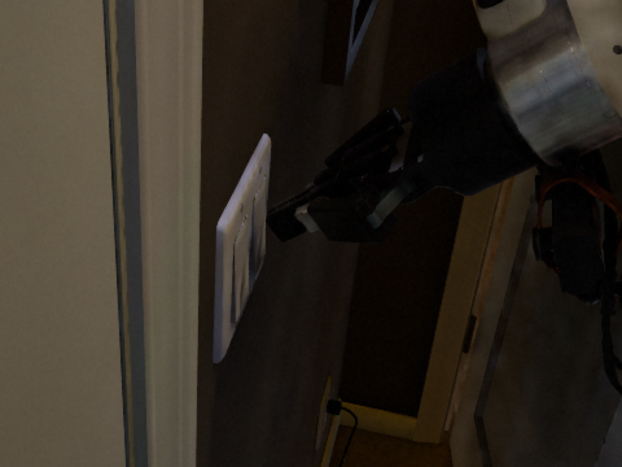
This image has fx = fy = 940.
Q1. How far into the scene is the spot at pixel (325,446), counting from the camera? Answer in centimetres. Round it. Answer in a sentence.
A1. From the viewpoint of this photo, the spot at pixel (325,446) is 193 cm away.

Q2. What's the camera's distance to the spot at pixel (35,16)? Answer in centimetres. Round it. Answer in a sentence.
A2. Relative to the camera, the spot at pixel (35,16) sits at a depth of 27 cm.

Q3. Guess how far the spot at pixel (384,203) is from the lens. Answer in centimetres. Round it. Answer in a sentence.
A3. The spot at pixel (384,203) is at a depth of 53 cm.

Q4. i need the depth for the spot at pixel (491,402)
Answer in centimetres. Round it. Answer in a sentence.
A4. In camera coordinates, the spot at pixel (491,402) has a depth of 174 cm.

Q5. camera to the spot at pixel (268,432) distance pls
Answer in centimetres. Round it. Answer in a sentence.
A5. The spot at pixel (268,432) sits 96 cm from the camera.

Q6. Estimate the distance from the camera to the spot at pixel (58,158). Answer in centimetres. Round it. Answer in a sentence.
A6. The image puts the spot at pixel (58,158) at a depth of 30 cm.

